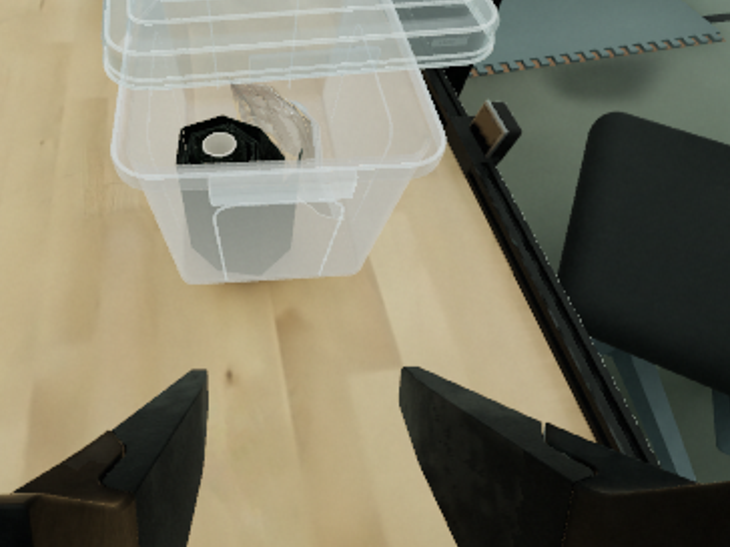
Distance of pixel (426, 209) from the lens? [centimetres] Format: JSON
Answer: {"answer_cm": 44.0}
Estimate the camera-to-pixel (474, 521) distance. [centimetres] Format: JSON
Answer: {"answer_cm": 8.7}
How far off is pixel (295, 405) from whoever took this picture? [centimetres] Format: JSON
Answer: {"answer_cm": 32.7}
